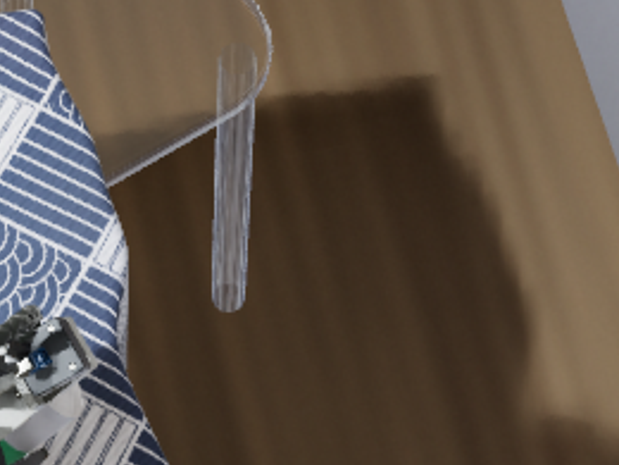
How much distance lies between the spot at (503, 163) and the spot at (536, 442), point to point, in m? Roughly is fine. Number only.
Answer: 0.3
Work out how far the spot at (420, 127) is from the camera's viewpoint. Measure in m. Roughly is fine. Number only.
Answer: 2.8
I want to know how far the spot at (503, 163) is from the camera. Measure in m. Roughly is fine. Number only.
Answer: 2.8
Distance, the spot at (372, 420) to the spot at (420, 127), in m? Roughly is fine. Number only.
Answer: 0.3
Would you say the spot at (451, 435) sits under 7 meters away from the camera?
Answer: Yes
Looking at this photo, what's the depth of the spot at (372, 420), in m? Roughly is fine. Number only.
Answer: 2.7
